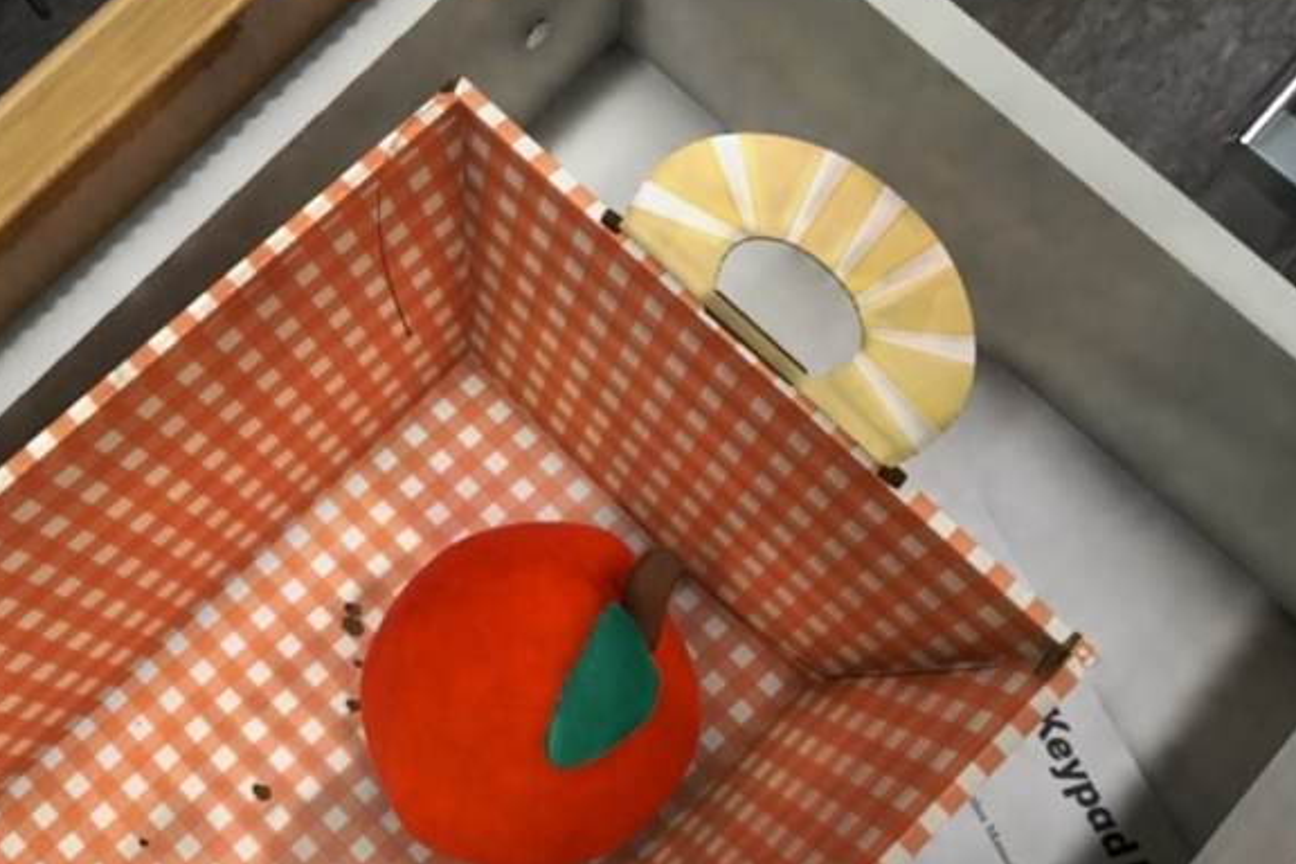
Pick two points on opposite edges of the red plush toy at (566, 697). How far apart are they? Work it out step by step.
True span ≈ 7.9 cm
Edges: (360, 697), (699, 697)
Apparent span = 699 - 360 = 339 px
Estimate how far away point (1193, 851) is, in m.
0.339
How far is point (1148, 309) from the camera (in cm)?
29.1
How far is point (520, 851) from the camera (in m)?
0.266
